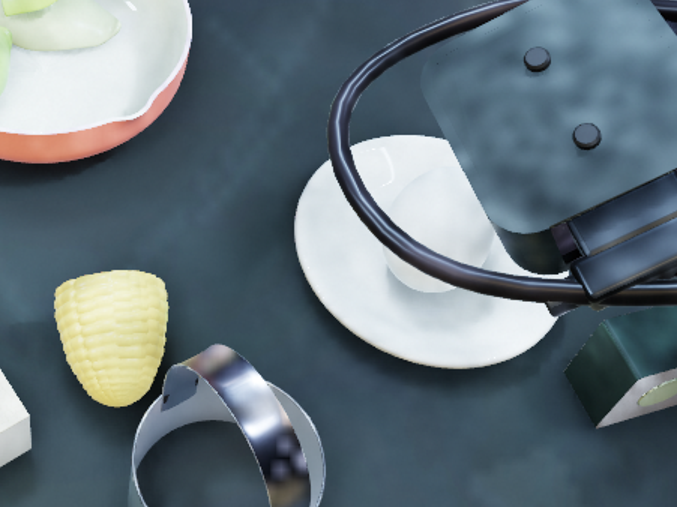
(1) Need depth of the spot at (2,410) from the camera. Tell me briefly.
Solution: Looks like 30.9 centimeters.
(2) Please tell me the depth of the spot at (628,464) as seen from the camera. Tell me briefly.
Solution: Close to 37.1 centimeters.
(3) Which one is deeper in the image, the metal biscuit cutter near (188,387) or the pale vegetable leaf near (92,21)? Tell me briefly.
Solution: The pale vegetable leaf sits farther back.
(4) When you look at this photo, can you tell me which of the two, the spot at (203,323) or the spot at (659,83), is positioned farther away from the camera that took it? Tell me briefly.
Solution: The spot at (203,323).
